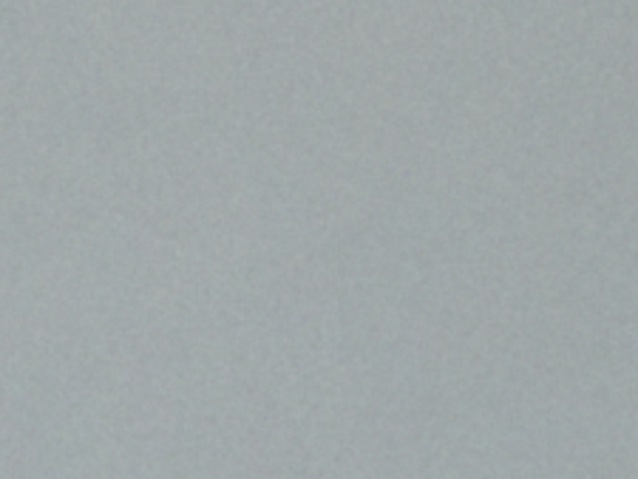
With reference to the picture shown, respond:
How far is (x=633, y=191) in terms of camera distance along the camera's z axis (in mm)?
637

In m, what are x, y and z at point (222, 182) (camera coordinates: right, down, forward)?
(-0.011, -0.006, 0.643)

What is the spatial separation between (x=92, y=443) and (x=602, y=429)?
5.7cm

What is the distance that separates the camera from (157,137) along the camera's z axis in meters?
0.647

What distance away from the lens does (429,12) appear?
65.2cm

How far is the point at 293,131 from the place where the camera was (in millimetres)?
646

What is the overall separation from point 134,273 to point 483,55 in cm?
4.8

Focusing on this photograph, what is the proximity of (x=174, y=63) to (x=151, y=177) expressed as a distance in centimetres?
1.5

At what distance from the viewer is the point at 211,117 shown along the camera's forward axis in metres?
0.648

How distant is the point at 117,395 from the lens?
63.0 cm

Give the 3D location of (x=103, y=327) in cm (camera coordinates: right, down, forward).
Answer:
(-2.4, 1.0, 63.5)

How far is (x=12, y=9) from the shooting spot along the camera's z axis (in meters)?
0.658

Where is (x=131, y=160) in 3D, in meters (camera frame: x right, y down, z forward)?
(-0.021, -0.009, 0.646)

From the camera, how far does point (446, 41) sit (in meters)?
0.650

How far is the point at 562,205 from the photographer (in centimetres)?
63.7
